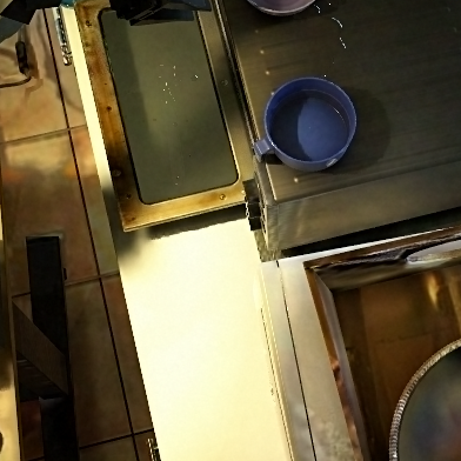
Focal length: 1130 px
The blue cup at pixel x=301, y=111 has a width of 0.11 m.
